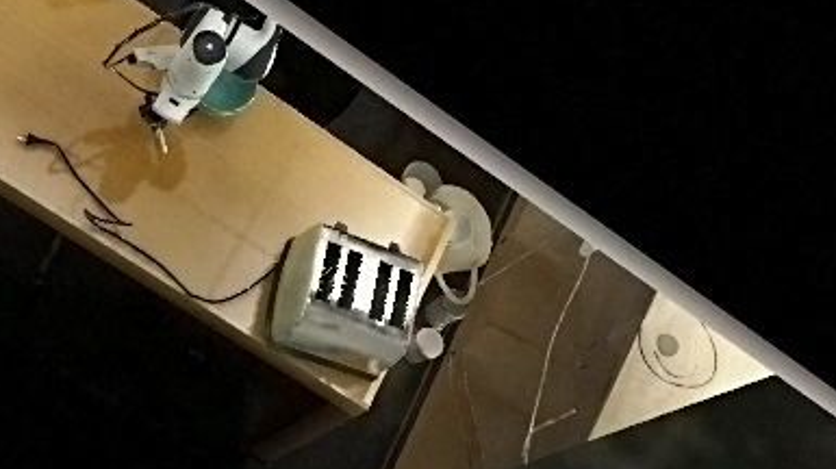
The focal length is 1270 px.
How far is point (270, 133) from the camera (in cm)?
291.0
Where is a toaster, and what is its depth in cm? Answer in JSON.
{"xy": [326, 270], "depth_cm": 275.8}
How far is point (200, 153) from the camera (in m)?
2.814
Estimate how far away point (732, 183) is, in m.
1.074
